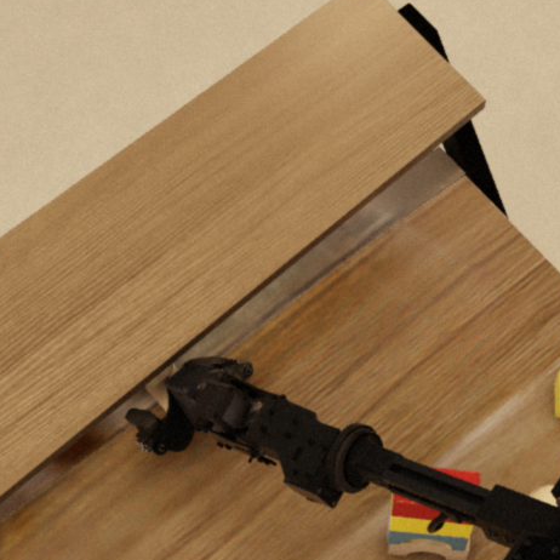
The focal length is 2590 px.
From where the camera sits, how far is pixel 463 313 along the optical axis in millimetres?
2085

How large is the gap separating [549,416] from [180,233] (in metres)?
0.335

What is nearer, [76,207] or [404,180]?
[76,207]

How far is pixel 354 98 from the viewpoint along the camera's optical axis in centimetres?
201.5

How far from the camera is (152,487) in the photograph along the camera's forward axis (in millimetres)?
2009

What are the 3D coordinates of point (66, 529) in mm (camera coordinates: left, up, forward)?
(165, -192, 1991)

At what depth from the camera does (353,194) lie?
6.493ft

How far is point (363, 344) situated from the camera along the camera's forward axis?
6.789 ft

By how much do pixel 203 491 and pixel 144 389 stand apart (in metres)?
0.096

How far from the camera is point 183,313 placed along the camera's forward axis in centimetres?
193.0

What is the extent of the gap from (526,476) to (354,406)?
0.478 ft

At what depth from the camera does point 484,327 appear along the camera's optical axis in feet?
6.826

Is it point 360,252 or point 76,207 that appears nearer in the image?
point 76,207

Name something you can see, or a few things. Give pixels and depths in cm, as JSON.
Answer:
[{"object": "blue block", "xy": [460, 543], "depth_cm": 195.2}]

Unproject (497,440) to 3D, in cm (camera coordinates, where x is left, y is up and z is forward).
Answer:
(-17.1, -12.6, 203.9)

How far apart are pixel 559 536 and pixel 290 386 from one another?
1.423ft

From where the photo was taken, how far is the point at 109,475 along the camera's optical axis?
2.011 metres
